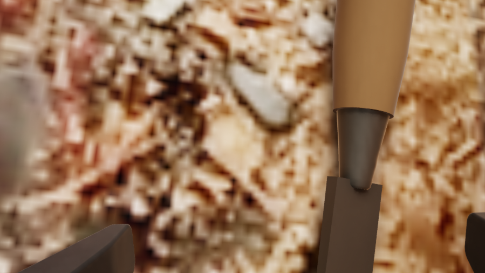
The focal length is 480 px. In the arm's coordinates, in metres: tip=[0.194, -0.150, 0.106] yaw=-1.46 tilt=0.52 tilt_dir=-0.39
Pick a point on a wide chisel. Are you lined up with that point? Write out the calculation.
Wide chisel: at (383, 53)
Where the gripper would land: (225, 232)
Error right in the picture: about 0.057 m
Error up in the picture: about 0.065 m
Picture right, in the arm's axes = (cos(yaw), sin(yaw)) = (cos(-1.46), sin(-1.46)) = (0.111, -0.994)
Picture up, in the arm's axes = (-sin(yaw), cos(yaw)) = (0.994, 0.111)
Move = error right * picture right + error up * picture up = 0.057 * (0.111, -0.994) + 0.065 * (0.994, 0.111) = (0.071, -0.049) m
Goal = tip + move = (0.194, -0.150) + (0.071, -0.049) = (0.265, -0.199) m
Distance to move = sqrt(0.071^2 + (-0.049)^2) = 0.086 m
Lined up (within 0.02 m)? 0.086 >= 0.02, so no
